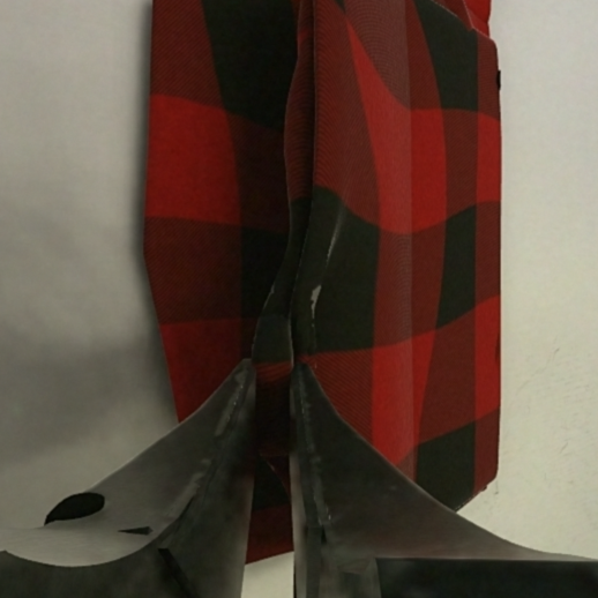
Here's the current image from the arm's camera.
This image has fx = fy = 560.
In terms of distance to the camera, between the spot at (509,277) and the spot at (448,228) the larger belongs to the spot at (509,277).
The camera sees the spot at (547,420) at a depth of 30.4 cm.
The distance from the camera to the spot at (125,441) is 18.6 cm.
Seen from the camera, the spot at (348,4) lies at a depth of 13.7 cm.
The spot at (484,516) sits 28.2 cm from the camera.
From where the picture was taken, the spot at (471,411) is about 23.1 cm away.
